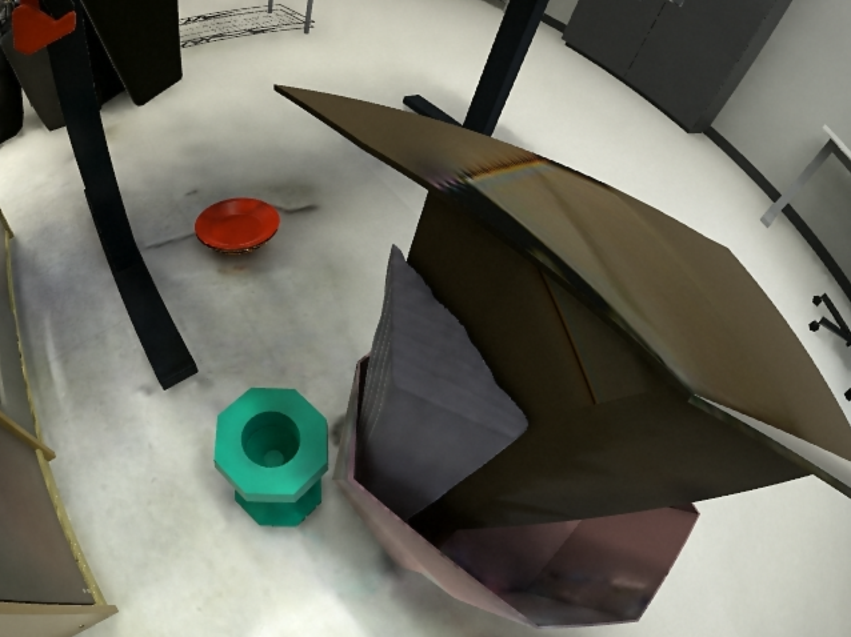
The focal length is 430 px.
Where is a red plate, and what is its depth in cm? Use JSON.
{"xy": [223, 217], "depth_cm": 83.3}
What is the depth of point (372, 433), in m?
0.386
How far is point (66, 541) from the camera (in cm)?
45.2
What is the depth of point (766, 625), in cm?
63.7
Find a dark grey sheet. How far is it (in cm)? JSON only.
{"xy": [428, 369], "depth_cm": 28.5}
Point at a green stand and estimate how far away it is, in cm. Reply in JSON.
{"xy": [258, 448], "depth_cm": 49.8}
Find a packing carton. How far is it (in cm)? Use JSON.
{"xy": [731, 397], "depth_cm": 15.8}
